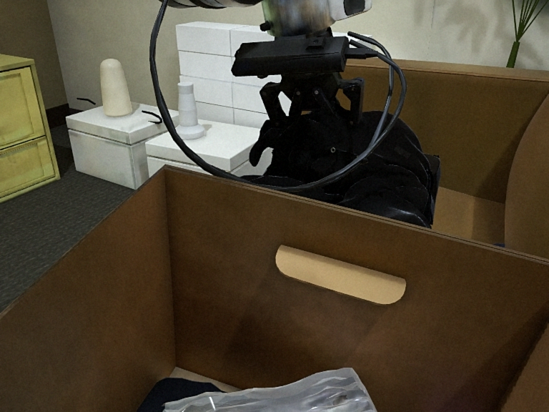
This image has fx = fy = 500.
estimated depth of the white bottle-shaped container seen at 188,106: 189.8 centimetres
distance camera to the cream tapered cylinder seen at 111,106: 216.9 centimetres
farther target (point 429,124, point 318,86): Point 429,124
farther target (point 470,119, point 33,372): Point 470,119
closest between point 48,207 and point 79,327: Point 79,327
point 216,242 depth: 42.7 centimetres
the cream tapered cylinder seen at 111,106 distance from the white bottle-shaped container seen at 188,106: 46.7 centimetres
